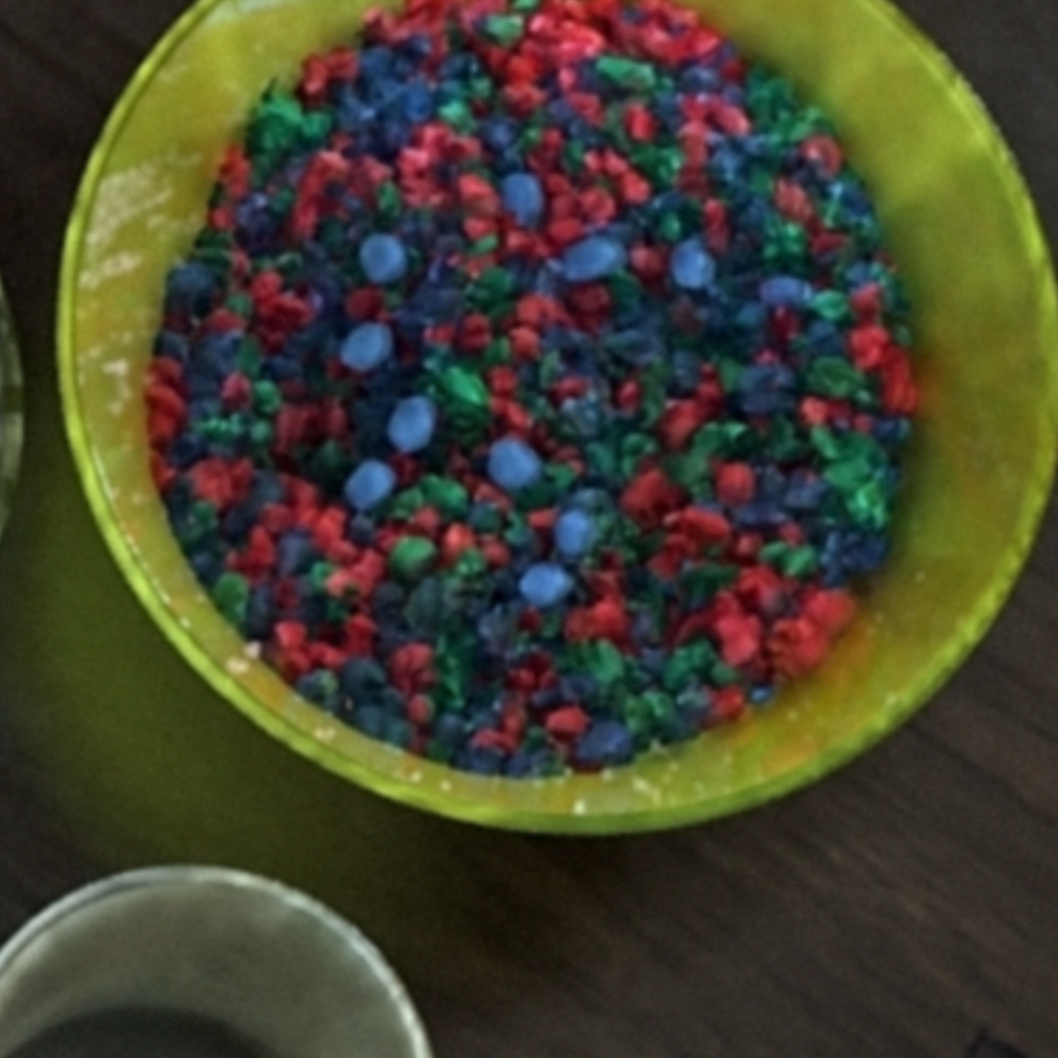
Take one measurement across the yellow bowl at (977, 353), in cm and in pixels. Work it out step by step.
True span ≈ 17.6 cm
Edges: (107, 124), (1015, 578)
Span in the image = √((1015 - 107)² + (578 - 124)²) = 1015 px
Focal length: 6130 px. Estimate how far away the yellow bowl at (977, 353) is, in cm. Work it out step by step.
Distance from the camera = focal length × true span / span in the image = 6130 × 17.6 / 1015 = 106.3 cm
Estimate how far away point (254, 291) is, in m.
1.10
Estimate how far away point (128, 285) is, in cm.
107.3
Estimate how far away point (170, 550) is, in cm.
106.2
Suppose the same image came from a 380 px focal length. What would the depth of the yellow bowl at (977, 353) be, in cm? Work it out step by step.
Distance from the camera = focal length × true span / span in the image = 380 × 17.6 / 1015 = 6.6 cm
